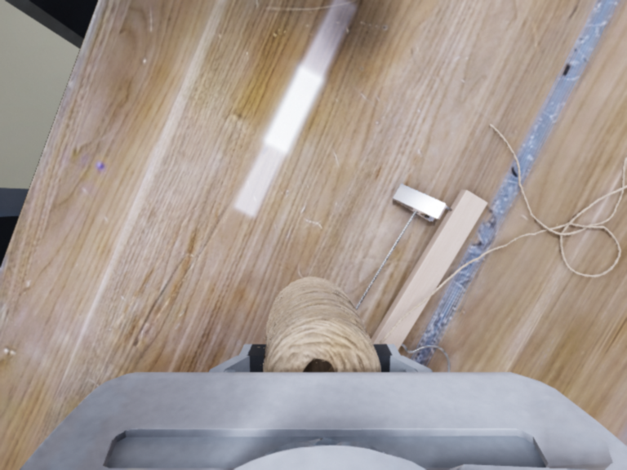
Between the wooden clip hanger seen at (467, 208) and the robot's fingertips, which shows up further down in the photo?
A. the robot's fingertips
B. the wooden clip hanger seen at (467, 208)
A.
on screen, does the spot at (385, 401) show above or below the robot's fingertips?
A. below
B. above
A.
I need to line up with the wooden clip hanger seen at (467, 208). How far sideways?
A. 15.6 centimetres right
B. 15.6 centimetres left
A.
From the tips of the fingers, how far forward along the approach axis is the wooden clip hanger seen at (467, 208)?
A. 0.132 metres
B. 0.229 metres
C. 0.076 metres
A.
